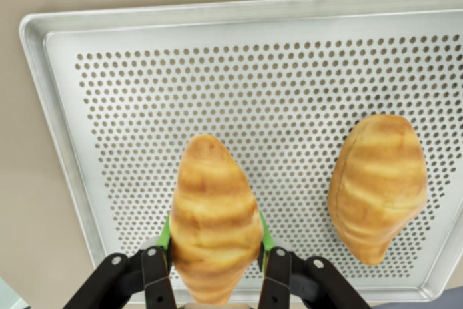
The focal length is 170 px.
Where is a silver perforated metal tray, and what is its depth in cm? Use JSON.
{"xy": [441, 244], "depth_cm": 19.7}
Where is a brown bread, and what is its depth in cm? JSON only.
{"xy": [218, 214], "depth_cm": 9.8}
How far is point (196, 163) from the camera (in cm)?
10.3
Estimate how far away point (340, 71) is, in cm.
14.6
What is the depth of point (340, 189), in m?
0.162
